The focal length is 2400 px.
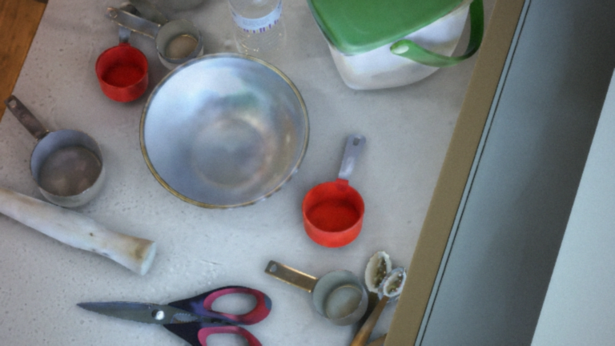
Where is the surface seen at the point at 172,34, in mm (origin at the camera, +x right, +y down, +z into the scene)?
(-163, -167, 2897)

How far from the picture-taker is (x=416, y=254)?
155.3 centimetres

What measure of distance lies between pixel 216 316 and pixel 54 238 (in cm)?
21.3

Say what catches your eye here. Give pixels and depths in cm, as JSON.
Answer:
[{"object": "red measuring cup", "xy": [125, 72], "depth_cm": 288.5}, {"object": "steel mixing bowl", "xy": [209, 125], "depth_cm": 286.1}, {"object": "scissors", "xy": [151, 311], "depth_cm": 277.2}, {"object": "small steel measuring cup", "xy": [337, 307], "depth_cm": 277.0}, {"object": "whitish rolling pin", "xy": [128, 246], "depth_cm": 276.9}]

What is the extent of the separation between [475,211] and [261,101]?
4.086 ft

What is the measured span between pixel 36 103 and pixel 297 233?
0.356 m

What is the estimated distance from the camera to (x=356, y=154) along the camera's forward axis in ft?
9.268

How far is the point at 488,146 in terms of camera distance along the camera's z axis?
163.9 cm

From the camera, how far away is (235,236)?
9.223 feet

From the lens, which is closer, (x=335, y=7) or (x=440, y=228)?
(x=440, y=228)

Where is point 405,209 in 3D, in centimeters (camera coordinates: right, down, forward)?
(11.5, 4.3, 281.7)

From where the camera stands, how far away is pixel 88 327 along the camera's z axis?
9.112ft

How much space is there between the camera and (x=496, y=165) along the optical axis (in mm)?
1634

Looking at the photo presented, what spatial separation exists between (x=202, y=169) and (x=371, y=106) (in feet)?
0.707

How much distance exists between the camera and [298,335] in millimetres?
2766

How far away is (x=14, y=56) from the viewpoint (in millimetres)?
3905

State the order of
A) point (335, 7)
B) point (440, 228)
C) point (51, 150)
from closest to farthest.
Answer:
point (440, 228) < point (335, 7) < point (51, 150)

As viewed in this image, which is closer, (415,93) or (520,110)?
(520,110)
